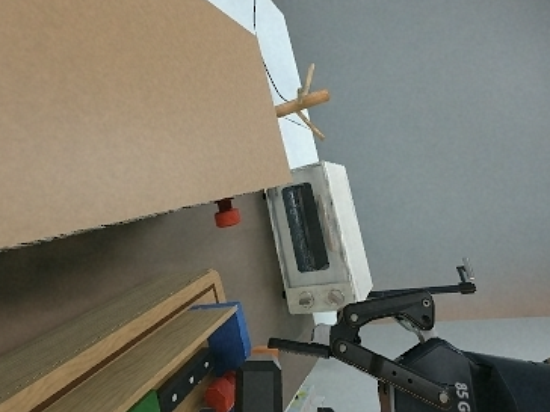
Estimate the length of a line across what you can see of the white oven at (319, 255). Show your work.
Actual size ≈ 35.9 cm
Edges: (298, 167), (332, 310)
Size in the image = √((332 − 298)² + (310 − 167)²) = 147 px
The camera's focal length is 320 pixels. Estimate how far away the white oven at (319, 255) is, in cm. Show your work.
Depth = focal length × actual size ÷ size in the image = 320 × 35.9 ÷ 147 = 78.1 cm
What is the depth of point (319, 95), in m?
0.587
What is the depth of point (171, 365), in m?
0.265
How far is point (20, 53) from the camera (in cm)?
16.6
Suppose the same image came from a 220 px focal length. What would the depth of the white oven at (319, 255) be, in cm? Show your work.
Depth = focal length × actual size ÷ size in the image = 220 × 35.9 ÷ 147 = 53.7 cm
